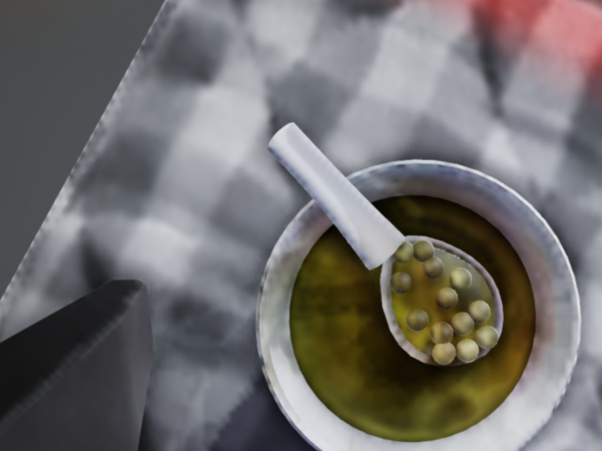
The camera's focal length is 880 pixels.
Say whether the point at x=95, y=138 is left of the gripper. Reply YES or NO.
YES.
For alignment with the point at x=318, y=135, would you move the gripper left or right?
Left.
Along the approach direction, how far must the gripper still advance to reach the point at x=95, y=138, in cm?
2.8cm.
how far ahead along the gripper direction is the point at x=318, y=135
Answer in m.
0.027m.
